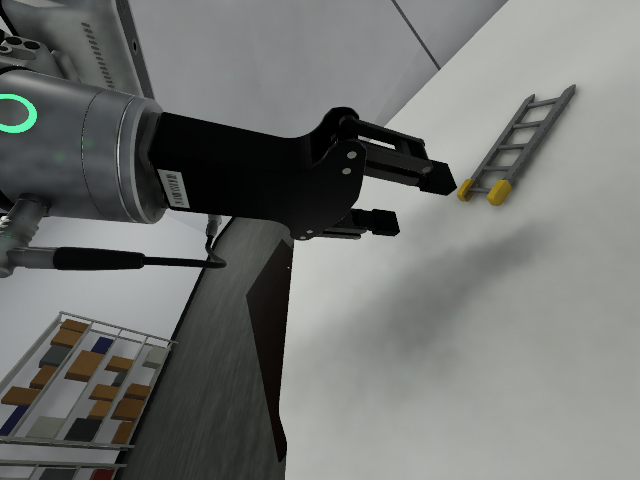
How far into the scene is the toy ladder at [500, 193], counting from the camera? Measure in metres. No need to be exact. 0.20m
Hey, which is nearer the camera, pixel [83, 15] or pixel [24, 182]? pixel [24, 182]
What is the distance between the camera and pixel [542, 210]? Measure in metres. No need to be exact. 0.18m
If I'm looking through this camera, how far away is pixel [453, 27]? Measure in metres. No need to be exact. 0.36m
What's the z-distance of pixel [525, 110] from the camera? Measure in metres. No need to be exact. 0.23m
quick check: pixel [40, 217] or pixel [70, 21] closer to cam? pixel [40, 217]
